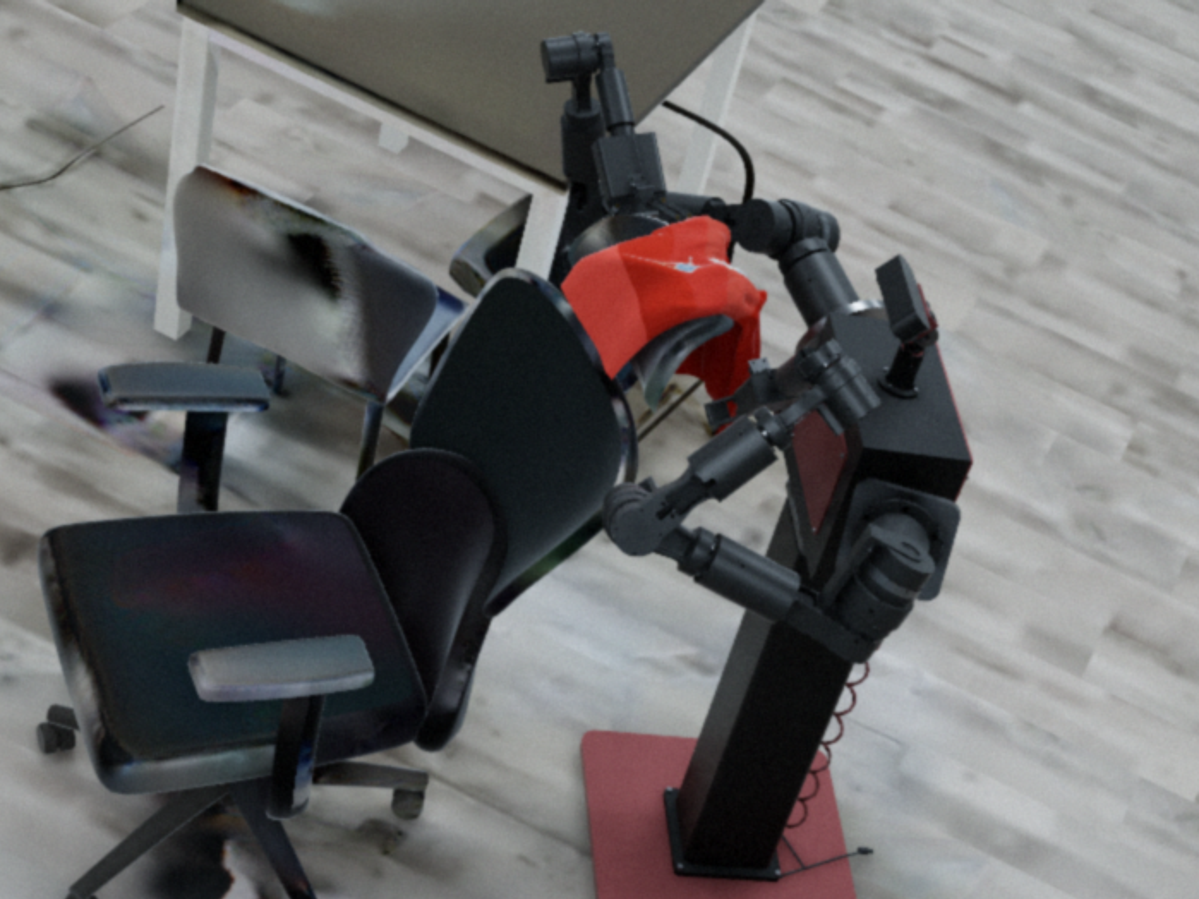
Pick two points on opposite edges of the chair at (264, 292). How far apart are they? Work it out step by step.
Physical size ~ 46.7 cm
Opposite edges: (173, 232), (402, 385)
Size in the image = sqrt((402 - 173)**2 + (385 - 232)**2) = 275 px
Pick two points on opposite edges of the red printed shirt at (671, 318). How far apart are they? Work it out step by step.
Physical size ~ 23.9 cm
Opposite edges: (600, 357), (747, 278)
Size in the image = sqrt((747 - 600)**2 + (357 - 278)**2) = 167 px
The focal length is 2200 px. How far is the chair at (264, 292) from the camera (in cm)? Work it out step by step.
Depth = focal length * physical size / size in the image = 2200 * 46.7 / 275 = 373.6 cm
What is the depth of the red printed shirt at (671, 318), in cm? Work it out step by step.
Depth = focal length * physical size / size in the image = 2200 * 23.9 / 167 = 314.9 cm
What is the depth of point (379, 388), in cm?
380.3
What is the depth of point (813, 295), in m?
3.424
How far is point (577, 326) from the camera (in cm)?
329.1
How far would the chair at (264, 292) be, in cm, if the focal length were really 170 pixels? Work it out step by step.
Depth = focal length * physical size / size in the image = 170 * 46.7 / 275 = 28.9 cm
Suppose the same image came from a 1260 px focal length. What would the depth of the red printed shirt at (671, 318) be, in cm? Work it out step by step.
Depth = focal length * physical size / size in the image = 1260 * 23.9 / 167 = 180.3 cm
